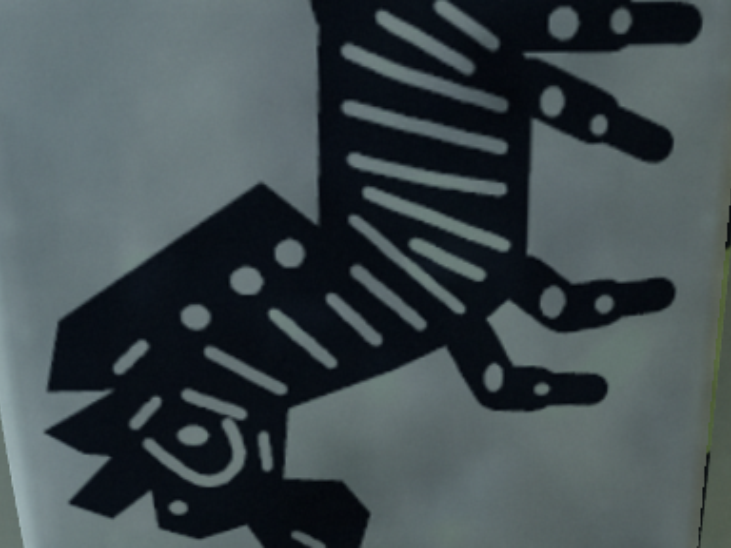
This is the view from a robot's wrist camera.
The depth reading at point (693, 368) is 111mm.
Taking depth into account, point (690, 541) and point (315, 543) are 42mm apart.
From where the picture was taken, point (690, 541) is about 120mm away.
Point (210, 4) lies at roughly 91mm from the camera.
